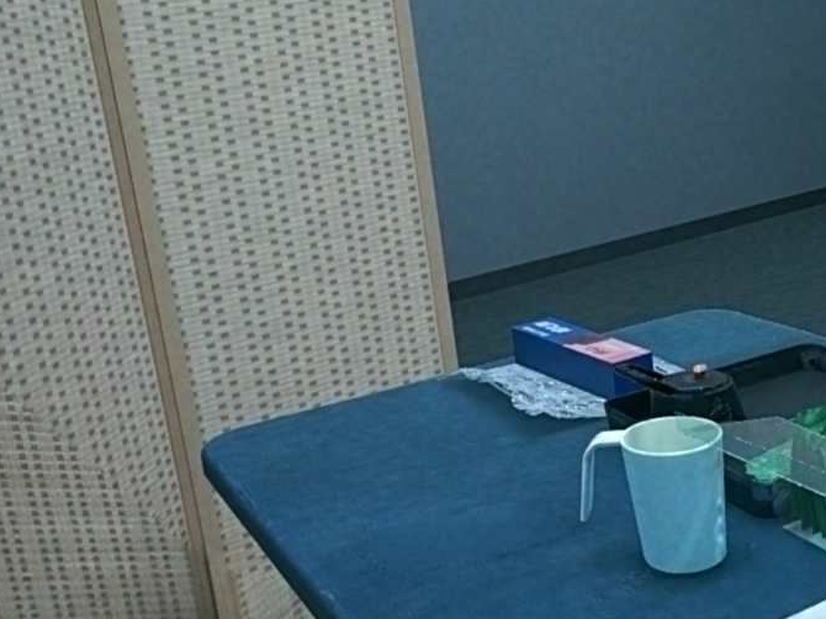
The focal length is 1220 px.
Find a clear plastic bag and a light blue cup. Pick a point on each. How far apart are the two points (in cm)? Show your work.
Clear plastic bag: at (520, 381), depth ≈ 136.7 cm
Light blue cup: at (681, 532), depth ≈ 91.7 cm
Gap across the image ≈ 15.6 cm
Depth gap = 136.7 − 91.7 = 45.0 cm
Total distance = √(gap across the image² + depth gap²) = √(15.6² + 45.0²) = 47.6 cm
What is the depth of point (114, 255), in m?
1.686
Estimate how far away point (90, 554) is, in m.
1.580
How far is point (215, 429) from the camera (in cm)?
184.2
